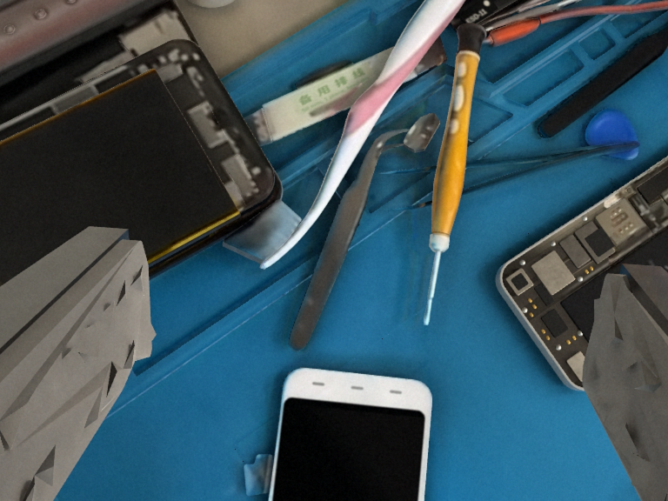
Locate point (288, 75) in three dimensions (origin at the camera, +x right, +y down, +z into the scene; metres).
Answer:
(-0.020, -0.077, 0.279)

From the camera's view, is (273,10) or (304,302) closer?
(304,302)

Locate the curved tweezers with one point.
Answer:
(303, 329)

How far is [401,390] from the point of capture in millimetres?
243

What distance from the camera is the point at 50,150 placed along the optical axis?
0.240 m

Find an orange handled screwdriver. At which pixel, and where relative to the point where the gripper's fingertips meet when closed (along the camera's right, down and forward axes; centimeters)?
(462, 88), offset (4.8, -7.4, 18.4)

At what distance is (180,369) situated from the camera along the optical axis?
0.252 metres

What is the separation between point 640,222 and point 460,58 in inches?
4.00

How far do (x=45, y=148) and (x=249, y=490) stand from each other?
14.7 centimetres

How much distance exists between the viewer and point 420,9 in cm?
26.8

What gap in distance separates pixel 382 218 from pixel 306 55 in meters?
0.081

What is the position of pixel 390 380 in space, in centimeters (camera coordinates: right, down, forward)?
(2.2, 5.0, 24.4)

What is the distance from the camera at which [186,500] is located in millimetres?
242

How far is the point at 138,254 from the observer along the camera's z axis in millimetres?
70

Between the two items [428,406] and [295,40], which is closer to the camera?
[428,406]

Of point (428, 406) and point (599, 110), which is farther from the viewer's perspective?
point (599, 110)

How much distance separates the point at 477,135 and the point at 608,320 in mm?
217

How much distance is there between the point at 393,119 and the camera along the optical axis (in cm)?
27.4

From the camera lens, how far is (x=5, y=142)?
0.788 ft
